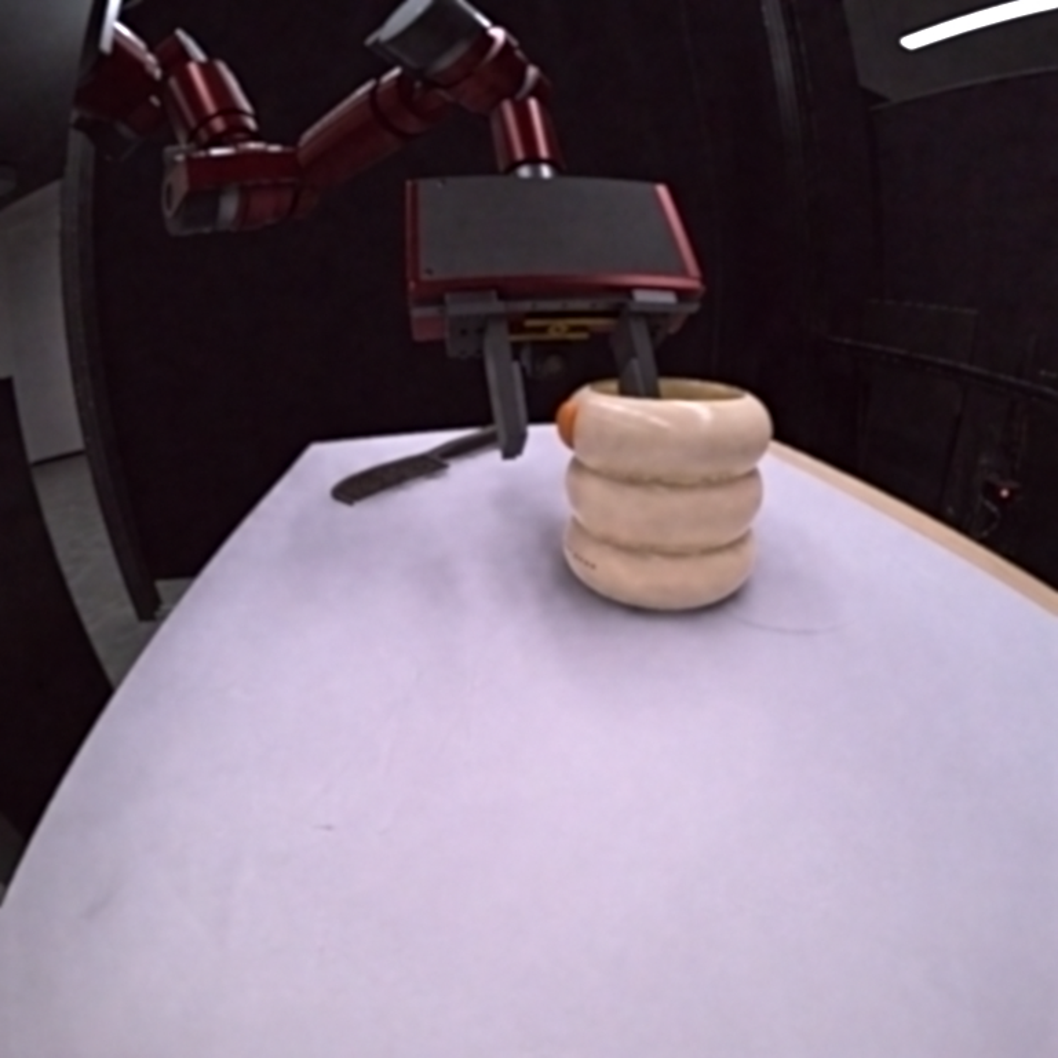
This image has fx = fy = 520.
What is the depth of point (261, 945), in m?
0.09
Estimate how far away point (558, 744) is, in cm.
16.6
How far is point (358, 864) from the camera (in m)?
0.12
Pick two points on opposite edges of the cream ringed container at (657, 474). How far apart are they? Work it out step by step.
Actual size ~ 9.4 cm
Opposite edges: (566, 493), (762, 493)
Size in pixels = 762 - 566 = 196 px
